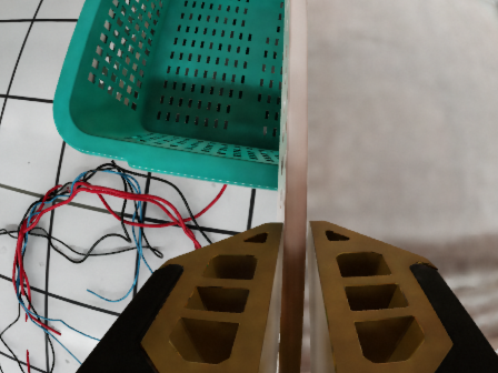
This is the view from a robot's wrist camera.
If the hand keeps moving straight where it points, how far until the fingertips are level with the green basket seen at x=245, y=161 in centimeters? roughly 9.0 cm
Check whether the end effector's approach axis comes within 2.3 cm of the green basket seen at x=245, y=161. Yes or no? no
